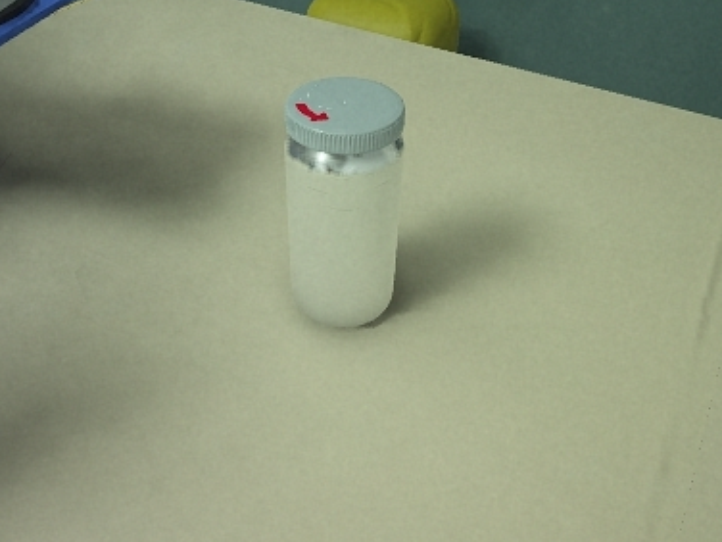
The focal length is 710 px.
### Does the round grey lid at pixel x=335, y=127 sit beyond the 60 centimetres mark from the camera? Yes or no?
no

### depth of point x=567, y=216
Measure in cm. Just the number.
43.5

### Give me the direct distance from point x=287, y=346 to the round grey lid at pixel x=335, y=127. Measure in cm. Just the number.
11.6

### How much farther away does point x=373, y=73 sit than point x=525, y=487? Measure in cm. Just the number.
27.9

### How far away does point x=713, y=114 sit from the point where this was shot? Measure in cm. Just the number.
98.3

### From the viewpoint of this shot, is point x=333, y=152 under 10 centimetres away? Yes or no?
no

